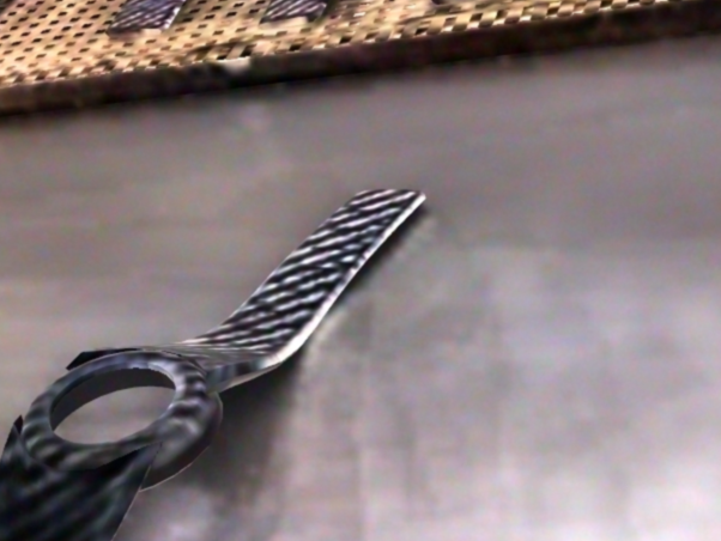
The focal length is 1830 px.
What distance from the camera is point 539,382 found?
0.336 metres

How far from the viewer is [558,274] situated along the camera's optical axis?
36.9 centimetres

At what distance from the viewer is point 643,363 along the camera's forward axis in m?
0.333

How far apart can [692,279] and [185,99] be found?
0.195 metres

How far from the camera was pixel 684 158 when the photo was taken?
0.399 m

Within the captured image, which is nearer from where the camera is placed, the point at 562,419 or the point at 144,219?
the point at 562,419

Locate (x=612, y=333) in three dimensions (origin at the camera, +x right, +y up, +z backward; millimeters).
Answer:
(48, -12, -344)

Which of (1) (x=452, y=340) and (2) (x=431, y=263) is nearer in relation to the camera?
(1) (x=452, y=340)

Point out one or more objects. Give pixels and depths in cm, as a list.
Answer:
- black striped strap (84,488): 31.7 cm

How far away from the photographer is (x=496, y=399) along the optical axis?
335 mm

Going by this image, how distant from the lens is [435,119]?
45.1 centimetres

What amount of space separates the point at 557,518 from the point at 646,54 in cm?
18.5

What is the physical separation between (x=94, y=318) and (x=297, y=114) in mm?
99

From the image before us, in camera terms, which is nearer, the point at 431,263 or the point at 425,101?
the point at 431,263

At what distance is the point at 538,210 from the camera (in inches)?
15.57

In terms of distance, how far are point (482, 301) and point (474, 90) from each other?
0.350 feet

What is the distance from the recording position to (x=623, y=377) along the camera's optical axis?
0.330m

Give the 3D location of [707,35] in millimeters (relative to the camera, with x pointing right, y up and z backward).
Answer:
(86, 59, -454)
